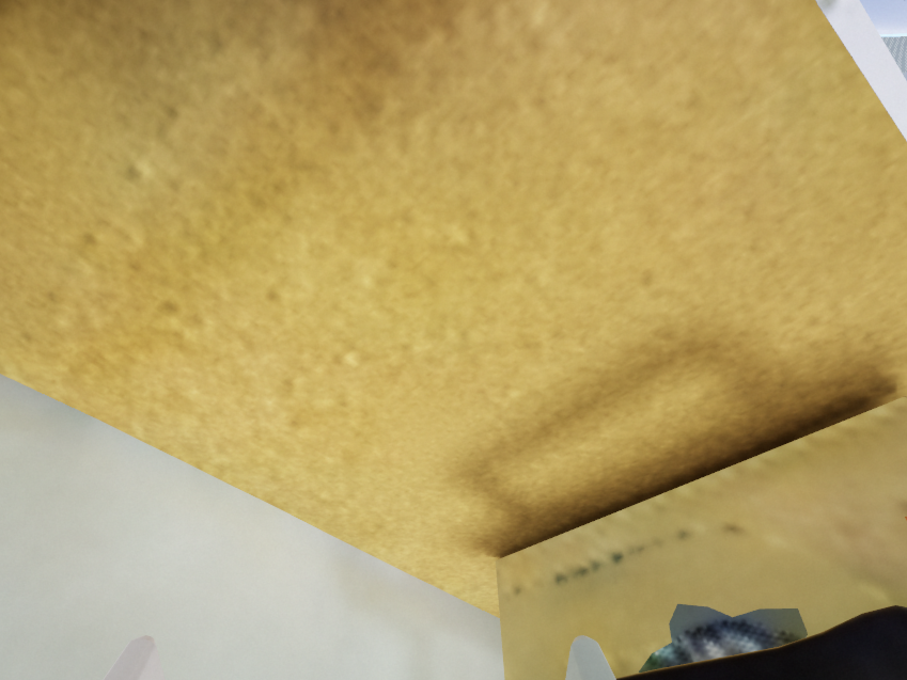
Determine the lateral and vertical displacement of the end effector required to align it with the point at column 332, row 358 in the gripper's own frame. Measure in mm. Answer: Go 44 millimetres left and 43 millimetres down.
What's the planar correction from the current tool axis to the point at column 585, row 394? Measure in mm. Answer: Go 125 millimetres right and 70 millimetres down.
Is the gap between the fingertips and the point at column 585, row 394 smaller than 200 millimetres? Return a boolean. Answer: False
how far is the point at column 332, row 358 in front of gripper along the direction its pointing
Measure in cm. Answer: The point at column 332, row 358 is 20.4 centimetres ahead.
